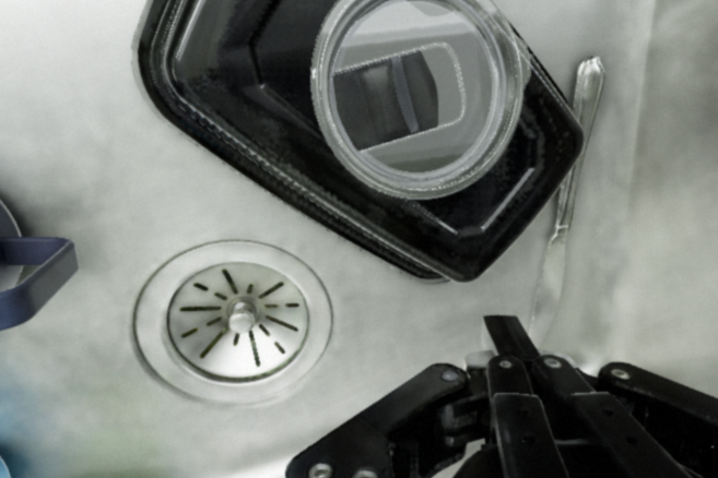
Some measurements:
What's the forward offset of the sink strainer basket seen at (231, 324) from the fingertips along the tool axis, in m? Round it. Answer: Around 0.08 m forward.
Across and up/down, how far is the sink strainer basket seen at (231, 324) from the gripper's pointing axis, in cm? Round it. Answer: The sideways and vertical offset from the gripper's axis to the sink strainer basket seen at (231, 324) is 15 cm left and 3 cm down.
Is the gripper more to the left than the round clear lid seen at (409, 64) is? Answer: No
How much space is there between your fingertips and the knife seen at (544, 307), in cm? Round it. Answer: 16 cm, roughly.
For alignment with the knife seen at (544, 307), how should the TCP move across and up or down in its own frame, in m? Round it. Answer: It's 0.07 m right and 0.04 m down in the gripper's frame.
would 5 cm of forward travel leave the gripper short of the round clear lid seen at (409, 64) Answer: No
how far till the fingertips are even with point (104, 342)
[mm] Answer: Point (104, 342) is 53 mm ahead.
